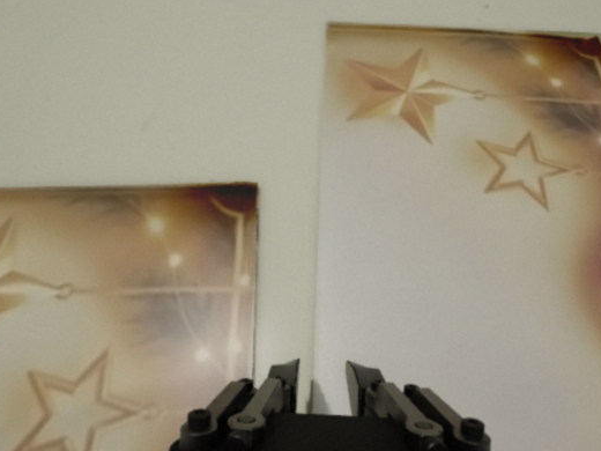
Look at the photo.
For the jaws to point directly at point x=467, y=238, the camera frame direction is up.
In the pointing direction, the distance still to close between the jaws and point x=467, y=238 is seven centimetres.
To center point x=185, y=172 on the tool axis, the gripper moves eleven centimetres left and twelve centimetres up.
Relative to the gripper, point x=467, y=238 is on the right.
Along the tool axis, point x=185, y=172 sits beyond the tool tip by ten centimetres.
